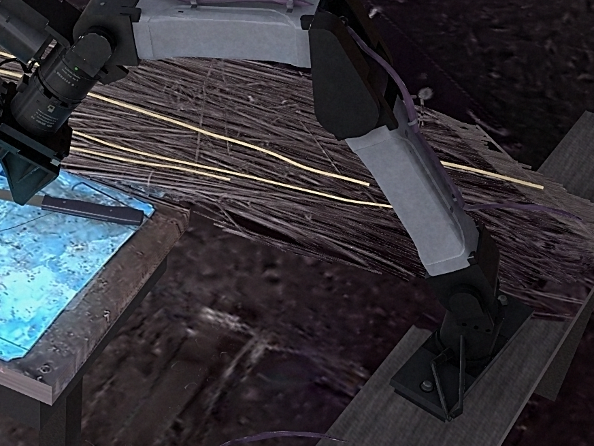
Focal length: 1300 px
[request] Looking at this photo, is point (141, 8) or the knife at (79, 210) farther from where the picture was taken?
[reply] From the camera's viewpoint, the farther of point (141, 8) and the knife at (79, 210) is the knife at (79, 210).
[request] Tell me: the pale yellow strand at (127, 105) or point (454, 263), which is nearer the camera?
[reply] Looking at the pale yellow strand at (127, 105) and point (454, 263), the camera sits closer to point (454, 263).
[request] I want to know how far point (17, 165) is from the camera.
[reply] From where the picture was taken, point (17, 165) is about 1.41 meters away.
[request] how far between the pale yellow strand at (127, 105) and point (17, 165)
[reply] The actual distance between the pale yellow strand at (127, 105) and point (17, 165) is close to 0.25 meters.
[request] How far does point (499, 210) lie from the point of view of this shot?
[reply] By my estimate, point (499, 210) is 1.64 meters from the camera.
[request] I need the actual distance from the knife at (79, 210) to point (499, 210), not the on-screen one.
[reply] The distance from the knife at (79, 210) to point (499, 210) is 0.52 meters.
